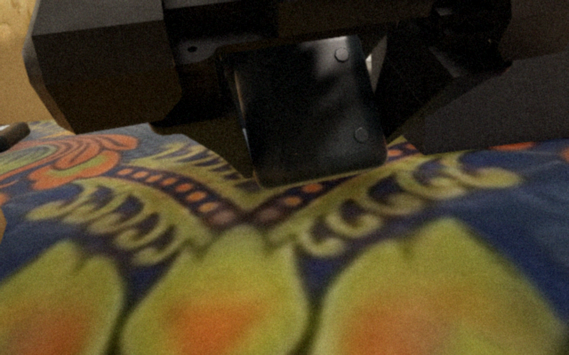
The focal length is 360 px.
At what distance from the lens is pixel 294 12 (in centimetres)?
9.9

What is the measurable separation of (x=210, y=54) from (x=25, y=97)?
0.61 metres

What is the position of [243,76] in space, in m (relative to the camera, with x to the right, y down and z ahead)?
(-0.020, -0.048, 0.171)

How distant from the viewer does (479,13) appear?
0.14 metres

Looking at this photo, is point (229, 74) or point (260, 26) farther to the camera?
point (229, 74)

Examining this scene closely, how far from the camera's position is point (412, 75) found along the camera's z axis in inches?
6.18

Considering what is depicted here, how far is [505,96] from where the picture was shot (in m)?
0.23

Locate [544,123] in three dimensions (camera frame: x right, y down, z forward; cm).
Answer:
(17.4, -3.6, 24.1)

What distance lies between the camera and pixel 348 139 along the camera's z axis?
16.8cm

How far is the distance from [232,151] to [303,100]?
0.143 ft

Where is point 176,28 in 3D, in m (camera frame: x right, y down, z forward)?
(-0.035, -0.049, 0.118)

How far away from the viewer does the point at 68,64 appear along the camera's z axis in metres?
0.10

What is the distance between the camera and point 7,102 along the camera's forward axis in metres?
0.58

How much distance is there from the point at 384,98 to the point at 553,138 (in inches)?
5.86

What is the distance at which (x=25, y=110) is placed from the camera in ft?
1.90

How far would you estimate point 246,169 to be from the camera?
0.18 meters

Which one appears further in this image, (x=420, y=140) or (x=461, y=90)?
(x=420, y=140)

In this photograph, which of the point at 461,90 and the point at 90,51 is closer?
the point at 90,51

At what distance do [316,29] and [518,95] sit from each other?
191 millimetres

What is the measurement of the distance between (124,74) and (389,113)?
0.12m

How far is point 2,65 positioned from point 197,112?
2.001 ft

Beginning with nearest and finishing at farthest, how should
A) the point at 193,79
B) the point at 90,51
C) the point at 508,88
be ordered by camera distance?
1. the point at 90,51
2. the point at 193,79
3. the point at 508,88

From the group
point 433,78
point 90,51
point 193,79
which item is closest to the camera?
point 90,51
